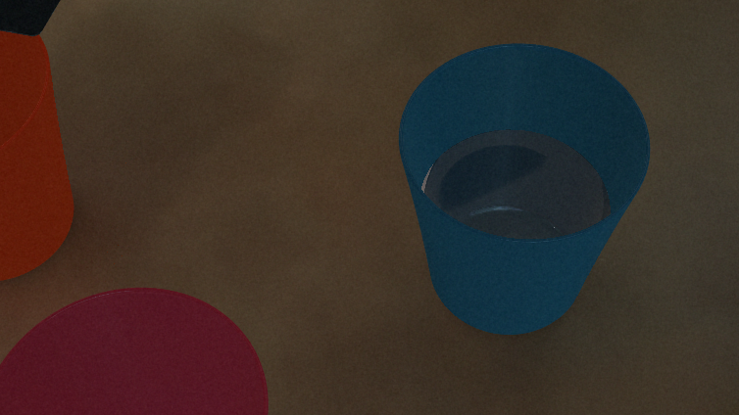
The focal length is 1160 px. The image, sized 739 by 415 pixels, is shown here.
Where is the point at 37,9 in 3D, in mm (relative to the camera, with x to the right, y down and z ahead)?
(-90, -54, 316)

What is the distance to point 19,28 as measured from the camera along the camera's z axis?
1.031 ft

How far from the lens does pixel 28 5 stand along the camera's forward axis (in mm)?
315

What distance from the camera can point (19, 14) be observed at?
1.031ft

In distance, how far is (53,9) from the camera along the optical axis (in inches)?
12.49

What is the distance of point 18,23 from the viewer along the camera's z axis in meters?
0.314

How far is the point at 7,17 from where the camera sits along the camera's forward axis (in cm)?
31.3

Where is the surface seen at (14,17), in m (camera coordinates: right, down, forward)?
(-0.096, -0.051, 0.314)

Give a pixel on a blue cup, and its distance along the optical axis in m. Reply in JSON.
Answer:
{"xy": [503, 116], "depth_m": 0.410}

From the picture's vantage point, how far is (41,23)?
1.037ft

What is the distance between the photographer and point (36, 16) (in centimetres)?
31.6
